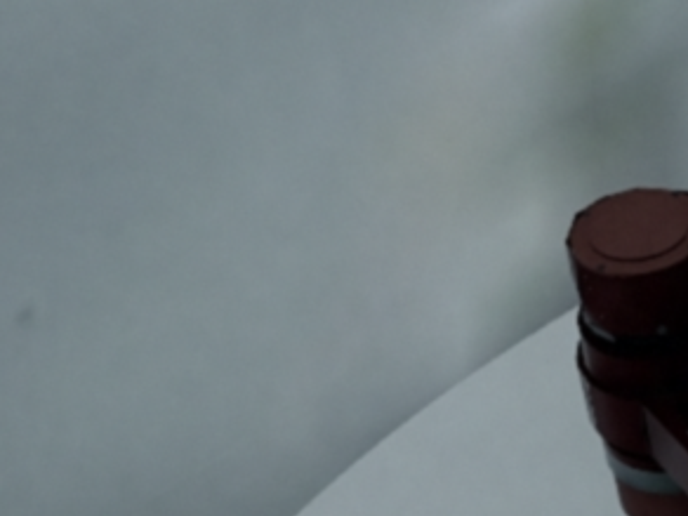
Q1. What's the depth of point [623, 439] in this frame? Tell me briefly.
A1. Somewhere near 1091 mm.

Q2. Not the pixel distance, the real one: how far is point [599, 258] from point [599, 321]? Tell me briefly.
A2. 30 mm or so.

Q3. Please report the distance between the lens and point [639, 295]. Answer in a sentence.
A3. Its depth is about 1041 mm.

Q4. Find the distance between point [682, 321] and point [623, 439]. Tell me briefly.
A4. About 71 mm.

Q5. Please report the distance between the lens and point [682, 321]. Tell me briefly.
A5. 1051 mm from the camera.

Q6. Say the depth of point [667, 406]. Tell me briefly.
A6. About 1063 mm from the camera.

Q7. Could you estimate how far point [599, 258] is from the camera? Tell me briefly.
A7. Maybe 1050 mm.

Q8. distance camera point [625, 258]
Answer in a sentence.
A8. The camera is 1043 mm from point [625, 258].

